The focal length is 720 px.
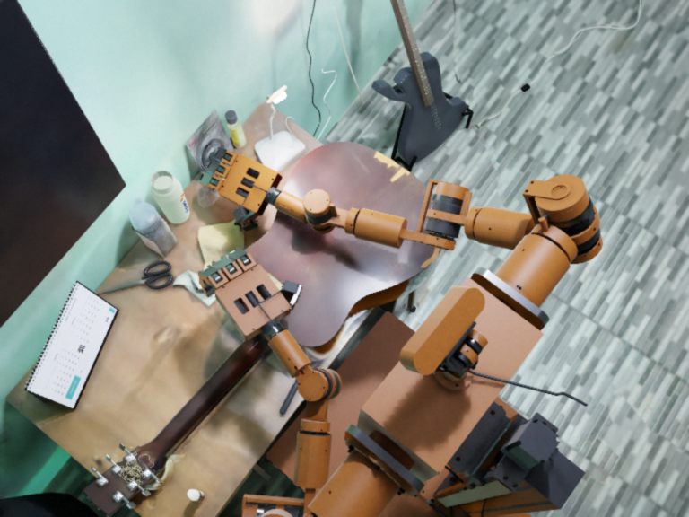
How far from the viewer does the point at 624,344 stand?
8.485 ft

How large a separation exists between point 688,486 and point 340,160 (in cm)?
162.4

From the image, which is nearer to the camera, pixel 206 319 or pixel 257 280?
pixel 257 280

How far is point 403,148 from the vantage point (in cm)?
268.4

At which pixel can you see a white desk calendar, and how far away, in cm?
[86,344], 179.4 cm

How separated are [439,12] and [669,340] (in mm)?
1619

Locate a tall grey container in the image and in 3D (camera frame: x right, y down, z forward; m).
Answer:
(161, 238), at (-0.470, -0.052, 1.859)

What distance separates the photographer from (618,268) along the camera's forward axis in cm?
268.7

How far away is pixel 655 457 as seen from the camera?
8.036ft

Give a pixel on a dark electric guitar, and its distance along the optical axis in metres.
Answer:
(424, 118), 2.619 metres

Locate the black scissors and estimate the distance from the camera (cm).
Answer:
(146,280), 192.1 cm

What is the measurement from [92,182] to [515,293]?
89.6 cm

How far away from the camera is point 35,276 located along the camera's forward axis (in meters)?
1.536

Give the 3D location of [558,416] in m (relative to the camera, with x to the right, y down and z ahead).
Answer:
(0.735, 0.544, 2.492)

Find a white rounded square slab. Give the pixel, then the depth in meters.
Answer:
[273,149], 2.035 meters

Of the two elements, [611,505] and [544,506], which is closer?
[544,506]

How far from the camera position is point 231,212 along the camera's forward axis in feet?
6.565

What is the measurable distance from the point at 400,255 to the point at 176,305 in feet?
1.980

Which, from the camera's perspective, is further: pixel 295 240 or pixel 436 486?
pixel 436 486

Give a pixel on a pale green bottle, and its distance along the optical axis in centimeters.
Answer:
[175,210], 190.0 centimeters

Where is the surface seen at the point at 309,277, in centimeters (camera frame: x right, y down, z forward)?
(-8.7, 4.7, 178.5)

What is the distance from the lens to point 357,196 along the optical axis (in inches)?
73.65

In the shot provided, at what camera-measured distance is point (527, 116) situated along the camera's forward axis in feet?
9.552
